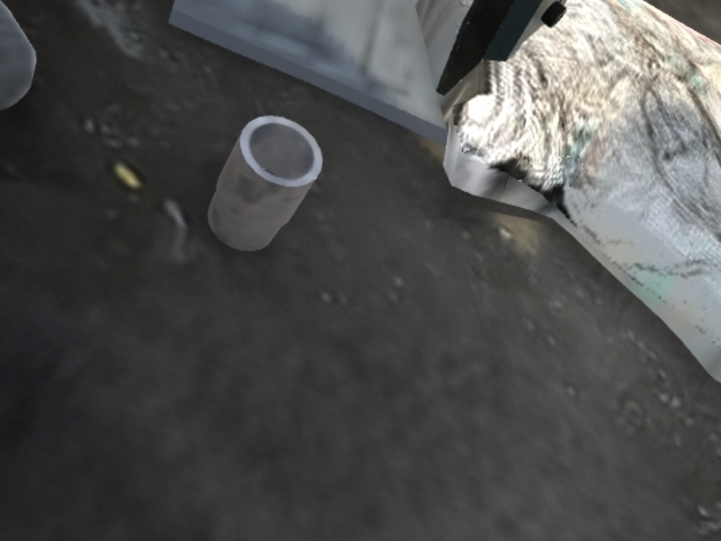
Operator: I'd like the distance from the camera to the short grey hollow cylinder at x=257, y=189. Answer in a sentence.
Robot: The short grey hollow cylinder at x=257, y=189 sits about 12.1 in away.
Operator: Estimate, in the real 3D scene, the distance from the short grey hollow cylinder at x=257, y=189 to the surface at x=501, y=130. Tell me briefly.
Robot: roughly 4.2 in
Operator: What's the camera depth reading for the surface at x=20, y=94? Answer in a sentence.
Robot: It's about 12.4 in away.
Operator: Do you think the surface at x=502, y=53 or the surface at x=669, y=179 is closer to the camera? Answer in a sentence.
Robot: It looks like the surface at x=502, y=53 is nearer.
